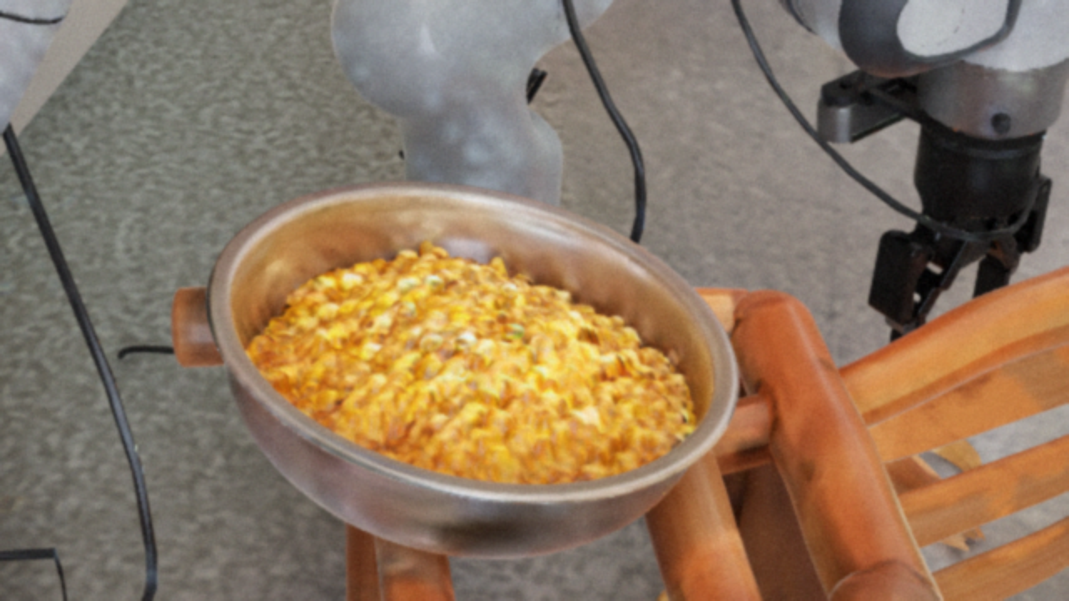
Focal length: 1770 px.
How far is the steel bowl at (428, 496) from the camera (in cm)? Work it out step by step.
Actual span ≈ 21.8 cm
Edge pixels: (207, 320), (727, 424)
Apparent span = √((727 − 207)² + (424 − 320)²) = 530 px
Depth = focal length × actual span ÷ apparent span = 1770 × 21.8 ÷ 530 = 72.8 cm
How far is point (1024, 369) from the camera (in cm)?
99.0
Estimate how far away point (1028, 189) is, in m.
1.102
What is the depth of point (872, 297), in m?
1.135
